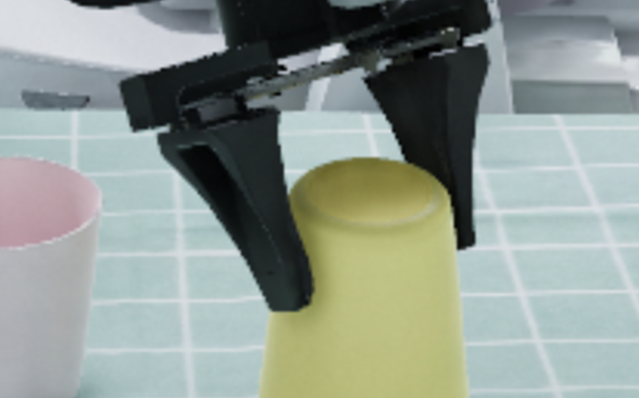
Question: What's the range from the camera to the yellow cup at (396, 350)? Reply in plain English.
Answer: About 77.8 centimeters.

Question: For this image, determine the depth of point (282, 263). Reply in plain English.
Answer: 76.7 centimeters or so.

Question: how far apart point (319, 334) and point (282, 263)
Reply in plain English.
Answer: Best guess: 3.0 centimeters.

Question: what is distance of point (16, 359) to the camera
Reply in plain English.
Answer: It's roughly 83.6 centimeters from the lens.

